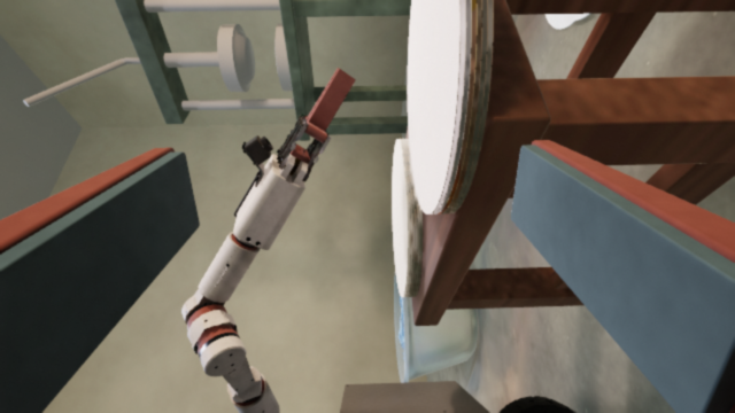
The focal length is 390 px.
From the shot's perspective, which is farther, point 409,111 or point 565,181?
point 409,111

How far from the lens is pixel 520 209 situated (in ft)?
0.305

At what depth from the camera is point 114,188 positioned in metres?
0.068

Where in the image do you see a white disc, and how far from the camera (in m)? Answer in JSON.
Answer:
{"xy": [440, 104], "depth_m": 0.233}

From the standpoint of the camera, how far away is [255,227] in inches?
16.25

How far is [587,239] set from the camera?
66 mm

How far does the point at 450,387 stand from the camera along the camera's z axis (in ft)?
2.099

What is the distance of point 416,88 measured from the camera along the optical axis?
0.327 meters

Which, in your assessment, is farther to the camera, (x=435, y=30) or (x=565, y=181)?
(x=435, y=30)

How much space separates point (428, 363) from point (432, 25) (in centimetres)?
113.4

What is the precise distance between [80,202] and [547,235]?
8.4cm

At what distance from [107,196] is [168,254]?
2.1 cm

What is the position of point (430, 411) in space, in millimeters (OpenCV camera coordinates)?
(81, 267, 509)

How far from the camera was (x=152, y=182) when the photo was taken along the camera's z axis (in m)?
0.076

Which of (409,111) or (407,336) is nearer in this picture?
(409,111)

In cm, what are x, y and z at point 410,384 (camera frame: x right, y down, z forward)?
(7.3, 30.3, 66.4)

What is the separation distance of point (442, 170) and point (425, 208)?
0.223 ft

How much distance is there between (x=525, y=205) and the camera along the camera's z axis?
90 mm
